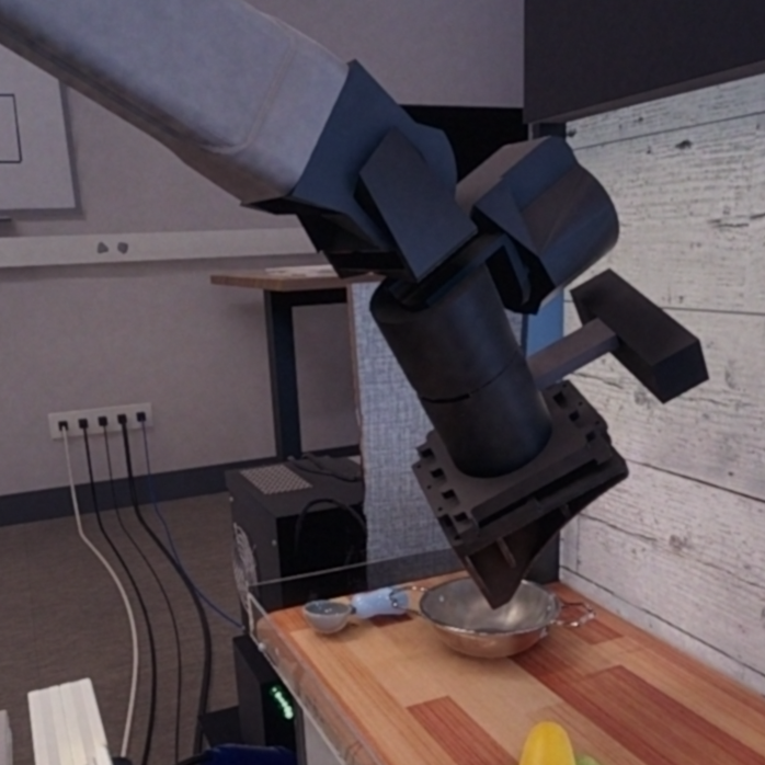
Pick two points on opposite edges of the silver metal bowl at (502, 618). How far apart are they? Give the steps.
True size ≈ 11.6 cm
Endpoints: (411, 613), (584, 623)
Apparent size = √((584 - 411)² + (623 - 613)²) = 173 px
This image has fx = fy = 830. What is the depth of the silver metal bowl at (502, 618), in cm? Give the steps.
Depth = focal length · true size / apparent size = 830 · 11.6 / 173 = 55.7 cm
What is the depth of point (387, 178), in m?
0.323
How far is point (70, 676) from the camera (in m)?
1.635
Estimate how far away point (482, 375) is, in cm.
38.2
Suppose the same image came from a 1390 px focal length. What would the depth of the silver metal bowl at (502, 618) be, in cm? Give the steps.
Depth = focal length · true size / apparent size = 1390 · 11.6 / 173 = 93.2 cm
